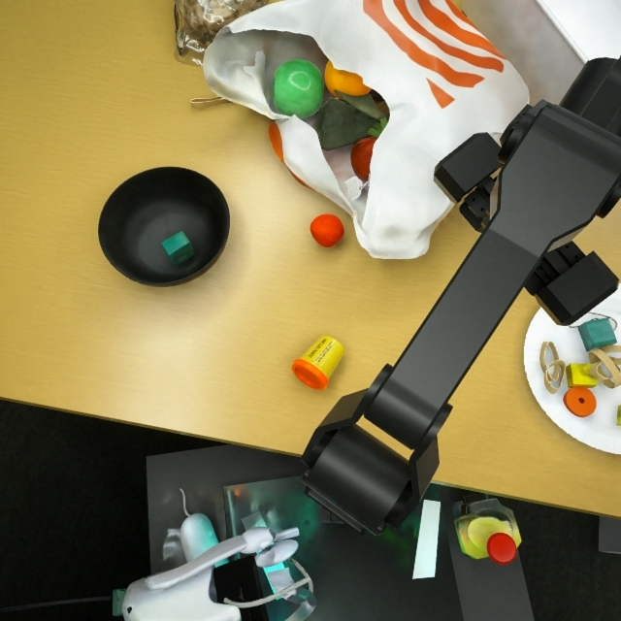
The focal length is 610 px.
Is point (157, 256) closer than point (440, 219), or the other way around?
point (440, 219)

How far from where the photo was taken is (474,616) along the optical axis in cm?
77.1

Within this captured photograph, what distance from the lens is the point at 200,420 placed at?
30.49 inches

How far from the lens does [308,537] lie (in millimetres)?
789

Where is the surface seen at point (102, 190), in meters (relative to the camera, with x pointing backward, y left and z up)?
(-0.889, 0.302, 0.174)

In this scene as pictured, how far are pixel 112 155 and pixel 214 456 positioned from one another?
46.5cm

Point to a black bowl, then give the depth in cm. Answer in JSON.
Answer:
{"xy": [152, 218], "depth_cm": 86.2}

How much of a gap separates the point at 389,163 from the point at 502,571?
53.9 centimetres

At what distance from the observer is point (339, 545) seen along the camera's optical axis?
78.6cm

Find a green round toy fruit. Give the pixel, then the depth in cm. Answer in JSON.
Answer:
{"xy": [289, 80], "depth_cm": 85.5}

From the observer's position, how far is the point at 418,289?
2.728 feet

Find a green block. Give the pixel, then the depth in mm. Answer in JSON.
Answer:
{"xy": [179, 245], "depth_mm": 814}

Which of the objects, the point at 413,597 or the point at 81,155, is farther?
the point at 81,155

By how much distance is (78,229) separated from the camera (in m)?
0.868

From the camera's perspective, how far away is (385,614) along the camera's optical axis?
758 millimetres

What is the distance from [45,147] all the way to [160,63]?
22.3 centimetres

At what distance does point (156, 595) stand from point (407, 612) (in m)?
0.319

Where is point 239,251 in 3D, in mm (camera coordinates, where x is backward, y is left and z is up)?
(-854, 99, 82)

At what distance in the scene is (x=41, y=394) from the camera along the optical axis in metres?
0.788

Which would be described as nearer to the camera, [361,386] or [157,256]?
[361,386]

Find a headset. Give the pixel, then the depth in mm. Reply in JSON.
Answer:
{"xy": [244, 593], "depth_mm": 641}
